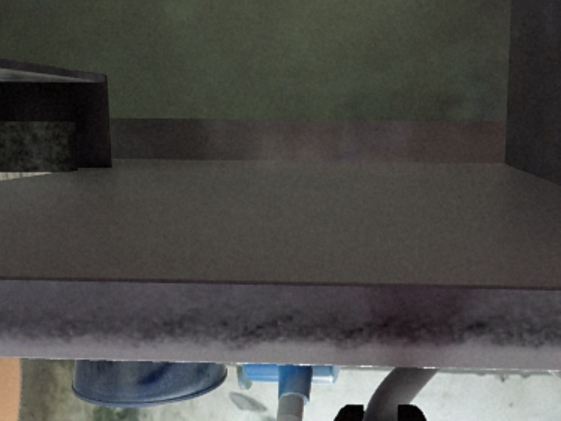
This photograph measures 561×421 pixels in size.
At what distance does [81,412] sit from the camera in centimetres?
48.7

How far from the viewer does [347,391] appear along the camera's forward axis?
0.453 meters

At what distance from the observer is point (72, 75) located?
1.101 feet

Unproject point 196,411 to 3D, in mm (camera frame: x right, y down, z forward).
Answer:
(-53, 129, 473)

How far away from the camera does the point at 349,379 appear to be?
17.79 inches

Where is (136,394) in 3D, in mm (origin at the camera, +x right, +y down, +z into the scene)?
(-70, 91, 368)

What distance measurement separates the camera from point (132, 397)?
36.8 centimetres

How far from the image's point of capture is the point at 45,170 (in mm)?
353

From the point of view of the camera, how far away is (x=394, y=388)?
106 mm

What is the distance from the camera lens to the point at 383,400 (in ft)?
0.328

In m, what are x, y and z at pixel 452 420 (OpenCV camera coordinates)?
(0.108, 0.132, 0.443)

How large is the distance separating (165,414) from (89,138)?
194 mm

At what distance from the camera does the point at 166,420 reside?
0.477 meters

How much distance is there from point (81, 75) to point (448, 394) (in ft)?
0.907
